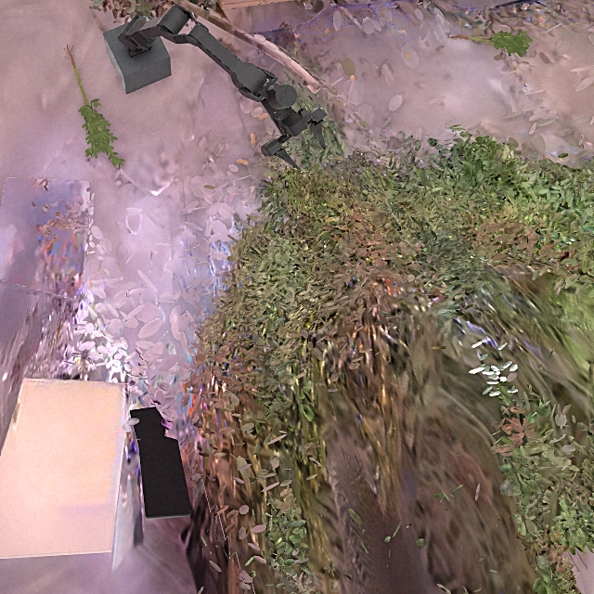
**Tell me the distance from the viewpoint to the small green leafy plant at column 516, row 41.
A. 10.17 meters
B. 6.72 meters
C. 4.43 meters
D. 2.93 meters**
C.

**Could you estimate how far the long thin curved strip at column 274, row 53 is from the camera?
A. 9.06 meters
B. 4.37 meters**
B.

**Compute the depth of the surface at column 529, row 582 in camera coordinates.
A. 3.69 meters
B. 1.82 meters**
A.

